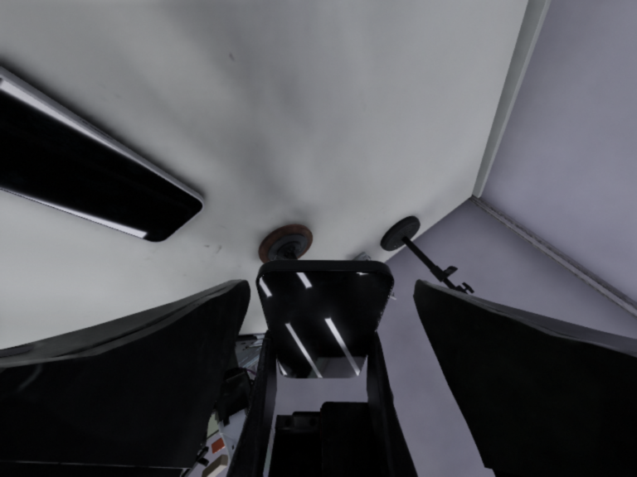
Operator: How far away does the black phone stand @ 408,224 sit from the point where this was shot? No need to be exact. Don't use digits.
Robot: Forty-nine centimetres.
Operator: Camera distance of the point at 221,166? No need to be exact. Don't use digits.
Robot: Twenty-one centimetres.
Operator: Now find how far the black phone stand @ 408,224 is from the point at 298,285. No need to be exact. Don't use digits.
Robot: Forty-five centimetres.
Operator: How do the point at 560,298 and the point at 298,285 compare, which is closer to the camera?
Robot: The point at 298,285.
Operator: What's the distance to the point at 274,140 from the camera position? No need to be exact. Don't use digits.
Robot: Twenty-one centimetres.
